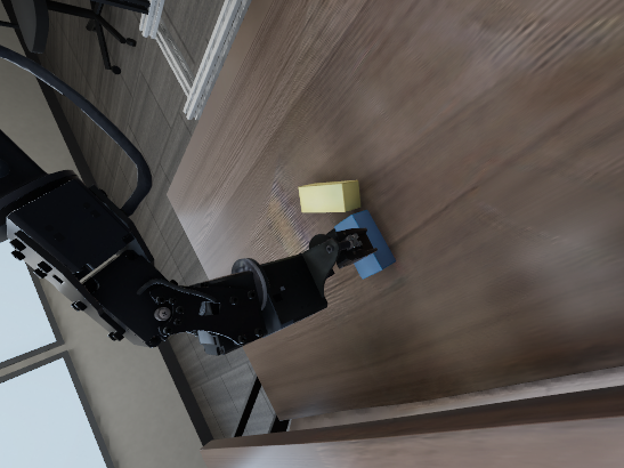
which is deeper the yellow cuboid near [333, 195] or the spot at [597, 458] yellow cuboid near [333, 195]
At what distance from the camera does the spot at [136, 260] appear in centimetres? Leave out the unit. 16.6
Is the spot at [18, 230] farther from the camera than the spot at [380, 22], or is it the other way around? spot at [380, 22]
